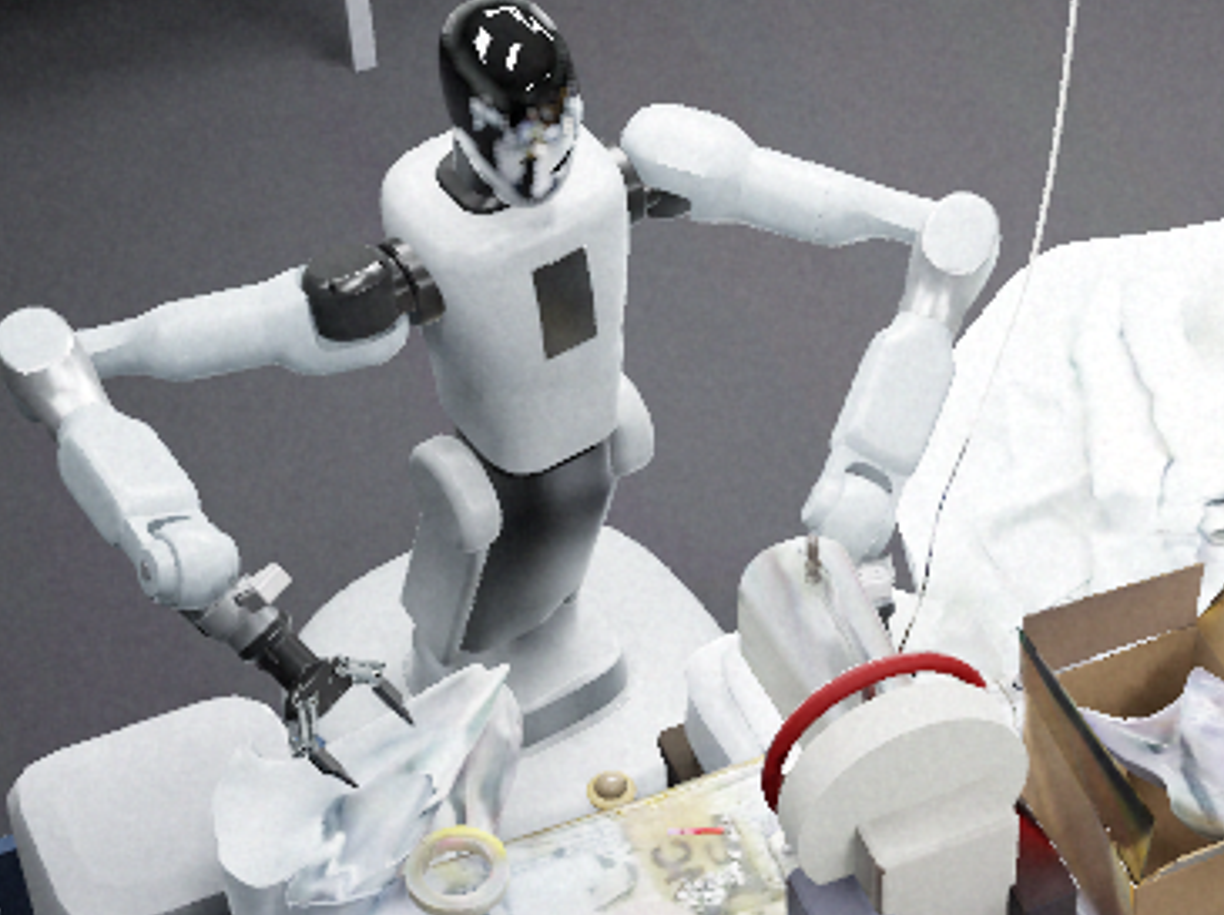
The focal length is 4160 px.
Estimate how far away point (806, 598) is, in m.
4.42
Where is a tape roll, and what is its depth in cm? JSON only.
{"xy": [464, 842], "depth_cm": 464.3}
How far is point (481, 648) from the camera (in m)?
5.32
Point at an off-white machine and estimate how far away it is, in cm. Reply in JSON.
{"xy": [907, 883], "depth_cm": 426.8}
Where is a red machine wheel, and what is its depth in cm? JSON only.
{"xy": [840, 692], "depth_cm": 423.1}
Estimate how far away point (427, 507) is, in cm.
495.9
